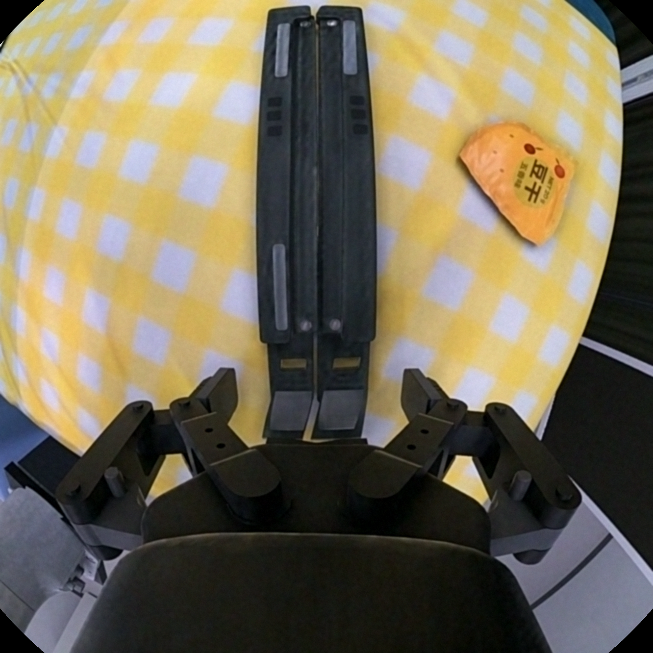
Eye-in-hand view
Q: Left or right: where is pixel (193, 305) relative to the jaws?
A: Left.
Q: How far from the tips of my gripper is the black folded stand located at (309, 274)? Report lengths in centimetres.
A: 5.7 cm.
Q: Say whether pixel (167, 311) is less than 8 cm from the pincer tips. (Y/N)
A: N.
Q: How far in front of the tool tip does pixel (107, 172) sit along the gripper's pointing direction, ignoring sideways offset? Report lengths in centimetres.
A: 3.0 cm.
Q: Tell me how much farther the gripper must advance to line up with pixel (193, 305). Report lengths in centimetres.
A: 3.0 cm.
Q: Is the target, pixel (107, 172), left or right of where the fingers are?
A: Left.
Q: Up-down offset from the TCP line to pixel (193, 305), per the wrist camera? Report lengths in centimetres.
A: Up 3.6 cm.
